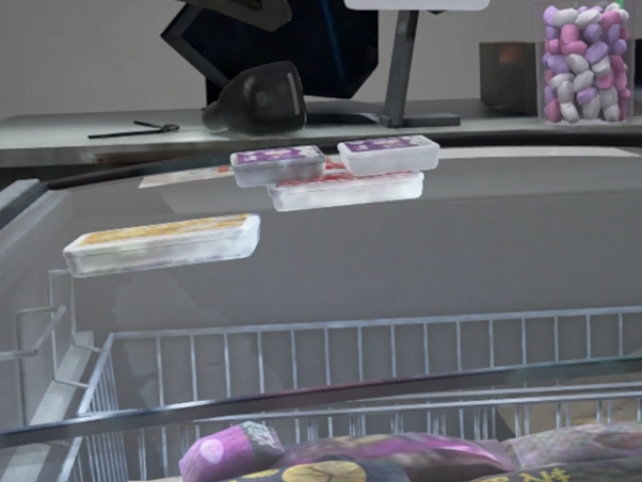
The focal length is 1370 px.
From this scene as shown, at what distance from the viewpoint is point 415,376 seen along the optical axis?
1.329ft

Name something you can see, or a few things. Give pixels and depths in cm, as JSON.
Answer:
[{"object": "black handheld barcode scanner", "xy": [262, 102], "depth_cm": 131.4}]

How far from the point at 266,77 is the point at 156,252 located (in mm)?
651

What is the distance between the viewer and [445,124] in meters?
1.388

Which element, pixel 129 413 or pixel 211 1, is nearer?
pixel 129 413

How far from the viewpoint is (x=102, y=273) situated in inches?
27.33

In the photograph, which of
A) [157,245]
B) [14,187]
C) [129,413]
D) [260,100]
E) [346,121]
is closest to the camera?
[129,413]

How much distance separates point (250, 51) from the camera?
1.488 m

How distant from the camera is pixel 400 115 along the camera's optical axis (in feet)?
4.510

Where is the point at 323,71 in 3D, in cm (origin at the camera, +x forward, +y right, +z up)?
(150.9, 0.3, 18.5)

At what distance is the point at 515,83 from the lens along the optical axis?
1618 millimetres

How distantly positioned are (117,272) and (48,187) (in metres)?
0.563

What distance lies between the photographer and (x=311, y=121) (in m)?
1.451

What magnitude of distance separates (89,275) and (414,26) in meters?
0.739

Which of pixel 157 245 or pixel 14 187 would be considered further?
pixel 14 187

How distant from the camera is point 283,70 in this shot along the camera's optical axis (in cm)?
132.3

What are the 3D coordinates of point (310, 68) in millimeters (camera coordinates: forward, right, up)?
(1505, -11, 188)

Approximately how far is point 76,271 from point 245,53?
82.4cm
